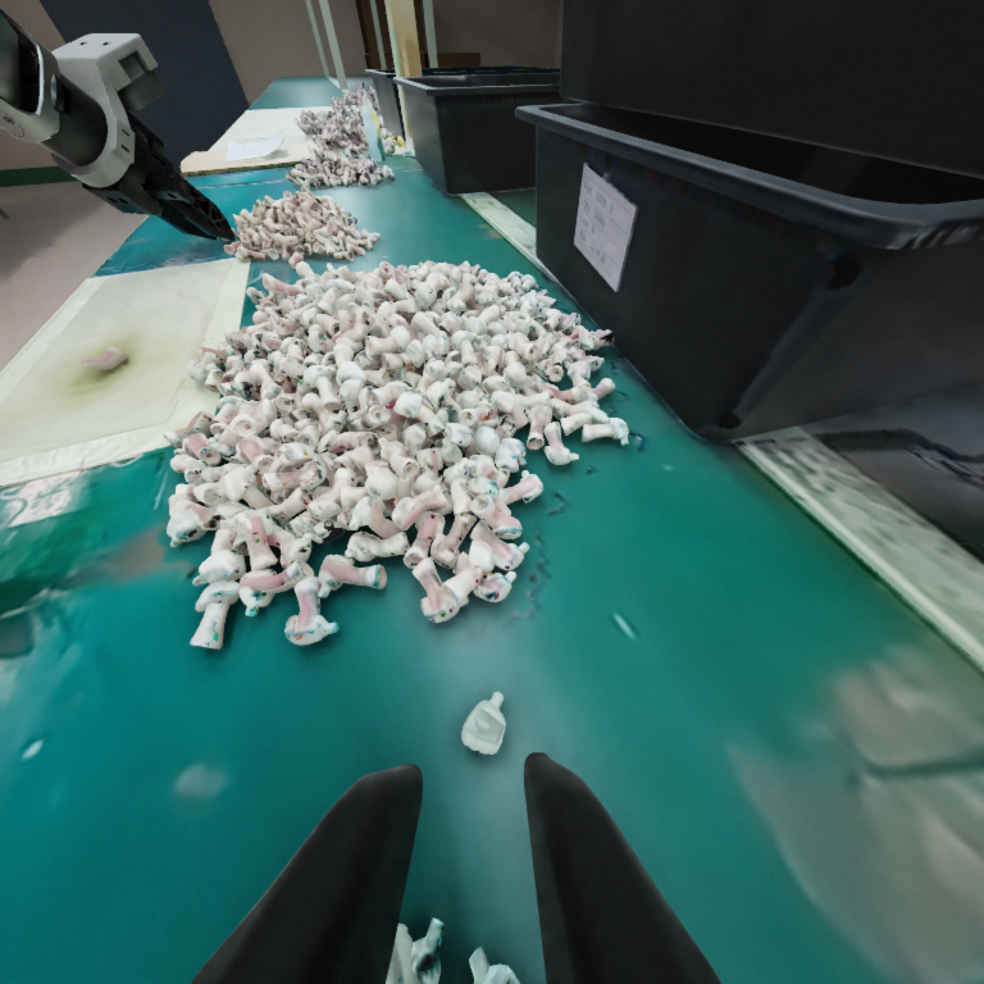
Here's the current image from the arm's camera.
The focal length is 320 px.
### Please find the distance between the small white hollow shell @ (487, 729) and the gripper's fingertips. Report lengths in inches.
0.9 inches

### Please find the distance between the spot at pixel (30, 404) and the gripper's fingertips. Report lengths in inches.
12.2 inches

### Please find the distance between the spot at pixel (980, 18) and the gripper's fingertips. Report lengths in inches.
10.0 inches

